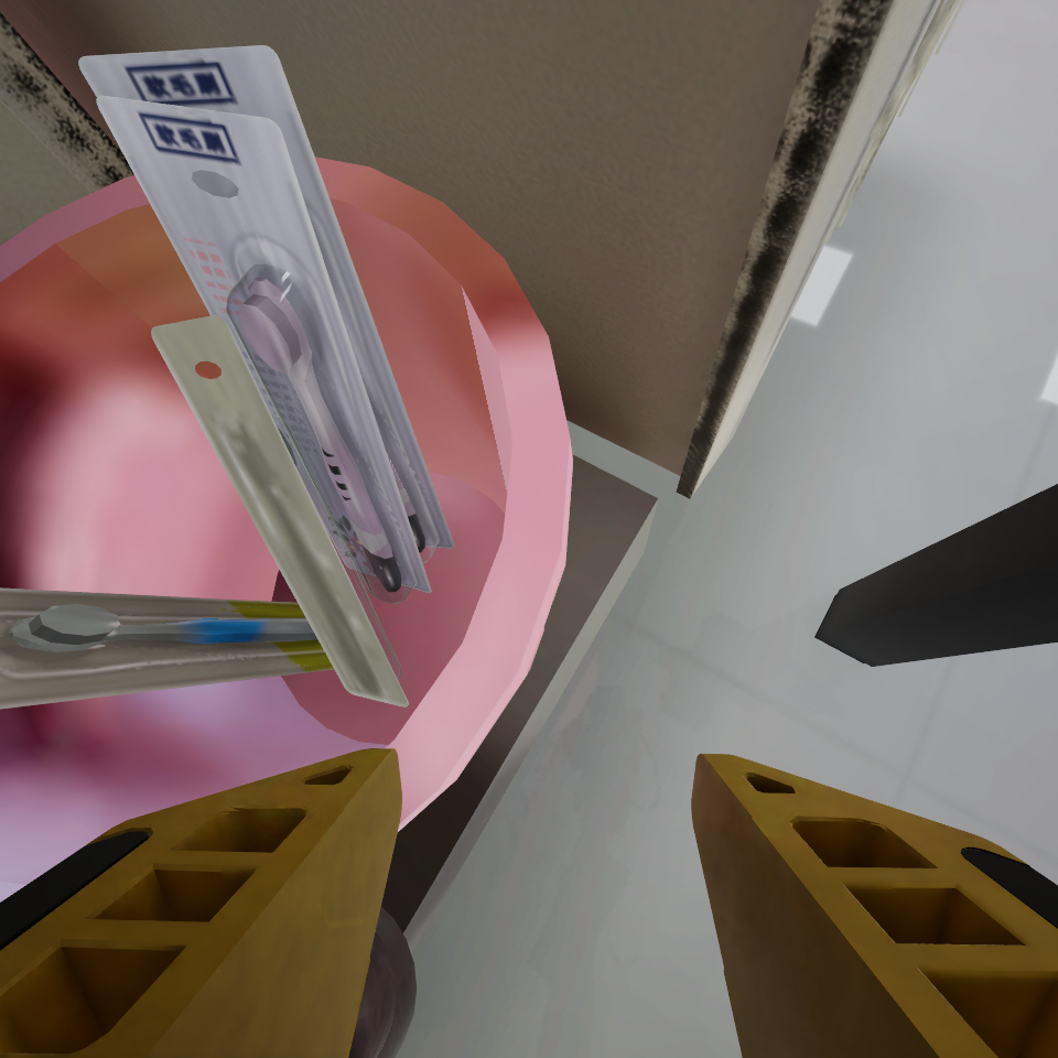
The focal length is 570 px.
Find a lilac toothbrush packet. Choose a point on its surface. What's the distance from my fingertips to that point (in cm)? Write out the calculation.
Where the fingertips would meet: pixel (542, 776), depth ≈ 9.3 cm
Lilac toothbrush packet: pixel (328, 398), depth ≈ 19.8 cm
Ahead = object depth - fingertip depth = 19.8 - 9.3 = 10.5 cm
Right of the fingertips ≈ -7.3 cm
Down from the fingertips ≈ -8.6 cm
Total distance = √(ahead² + right² + down²) = √(10.5² + (-7.3)² + (-8.6)²) = 15.4 cm
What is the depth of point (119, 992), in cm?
5.0
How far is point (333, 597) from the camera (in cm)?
26.6
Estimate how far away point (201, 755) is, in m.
0.223
